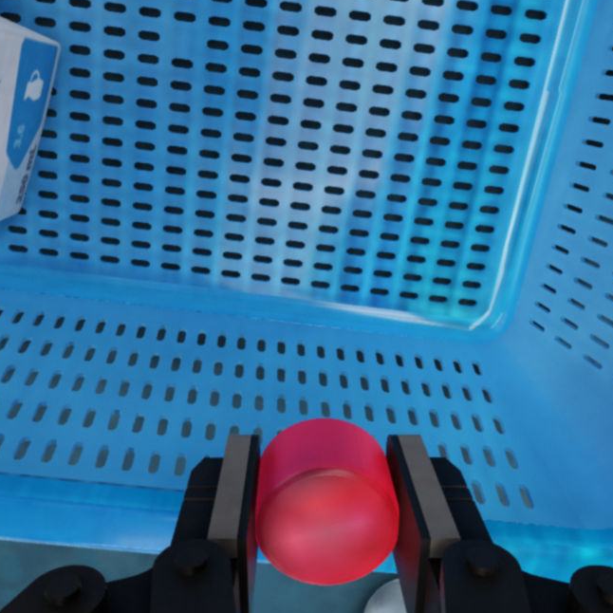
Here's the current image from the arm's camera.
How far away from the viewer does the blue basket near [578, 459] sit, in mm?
208 mm
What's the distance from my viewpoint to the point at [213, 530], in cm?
10.8 cm
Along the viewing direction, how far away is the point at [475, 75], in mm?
235 mm
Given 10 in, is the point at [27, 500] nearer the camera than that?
yes
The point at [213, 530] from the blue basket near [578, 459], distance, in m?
0.144 m
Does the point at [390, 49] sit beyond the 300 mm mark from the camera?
no
